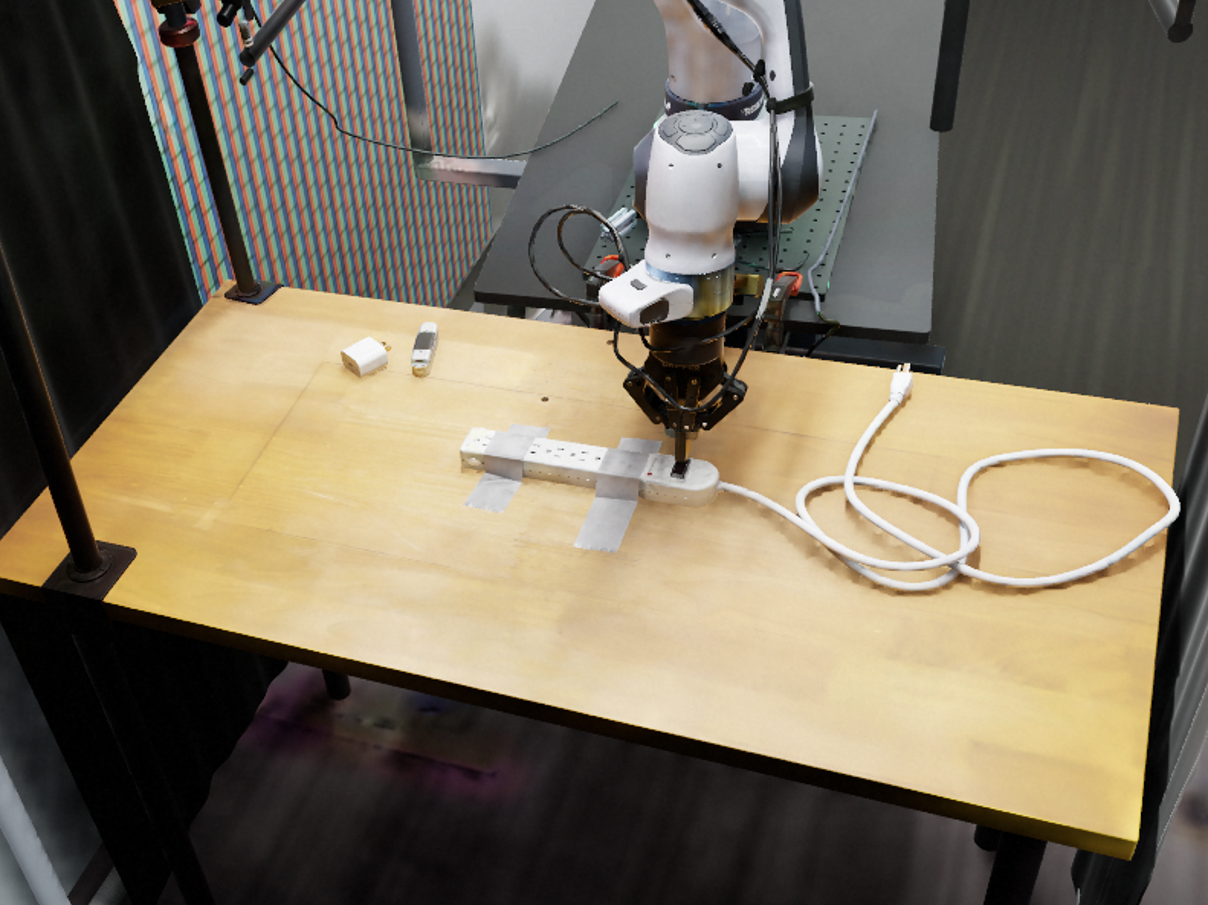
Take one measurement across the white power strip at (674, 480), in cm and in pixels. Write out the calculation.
Physical span ≈ 8.5 cm
Edge pixels: (641, 475), (720, 487)
Span in pixels = √((720 - 641)² + (487 - 475)²) = 80 px
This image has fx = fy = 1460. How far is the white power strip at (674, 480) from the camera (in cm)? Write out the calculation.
Distance from the camera = focal length · physical span / span in pixels = 1460 · 8.5 / 80 = 155.1 cm
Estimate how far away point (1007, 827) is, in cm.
125.6
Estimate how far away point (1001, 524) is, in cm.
149.0
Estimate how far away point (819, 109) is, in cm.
211.8
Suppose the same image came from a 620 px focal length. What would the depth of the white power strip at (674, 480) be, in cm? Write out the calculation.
Distance from the camera = focal length · physical span / span in pixels = 620 · 8.5 / 80 = 65.9 cm
